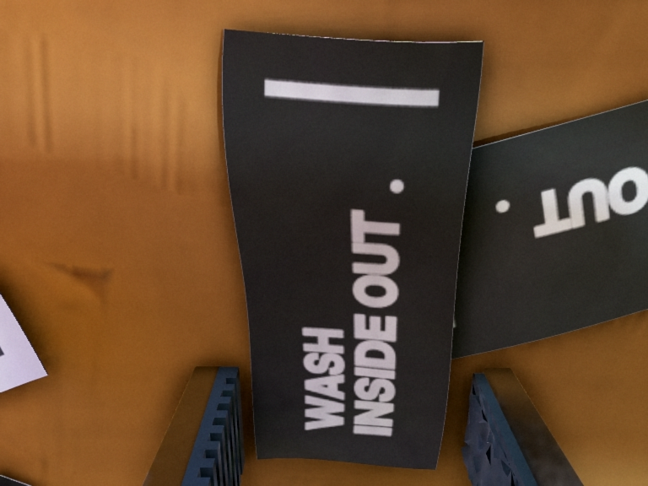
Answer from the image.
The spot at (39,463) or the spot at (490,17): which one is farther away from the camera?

Looks like the spot at (39,463).

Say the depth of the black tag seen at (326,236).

Somewhere near 97 mm.

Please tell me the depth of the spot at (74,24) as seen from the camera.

Looks like 89 mm.

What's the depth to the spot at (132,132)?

Its depth is about 95 mm.

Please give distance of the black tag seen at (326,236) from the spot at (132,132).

I'd say 38 mm.

